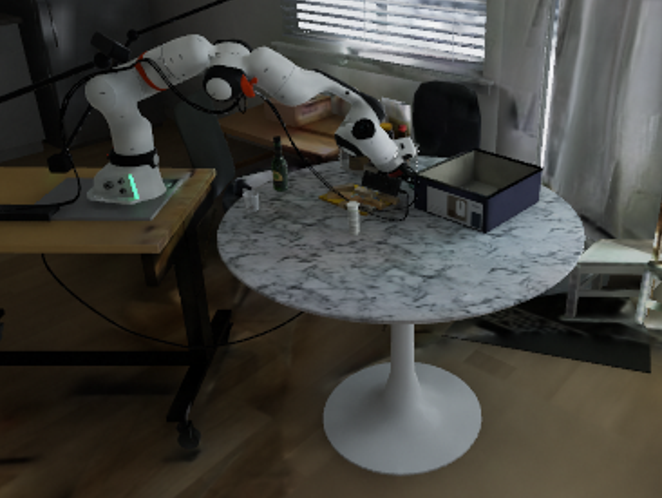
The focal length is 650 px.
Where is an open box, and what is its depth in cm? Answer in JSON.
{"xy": [478, 203], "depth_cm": 181.7}
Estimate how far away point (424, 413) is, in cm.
216.5
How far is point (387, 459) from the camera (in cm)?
204.1
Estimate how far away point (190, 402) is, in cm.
207.6
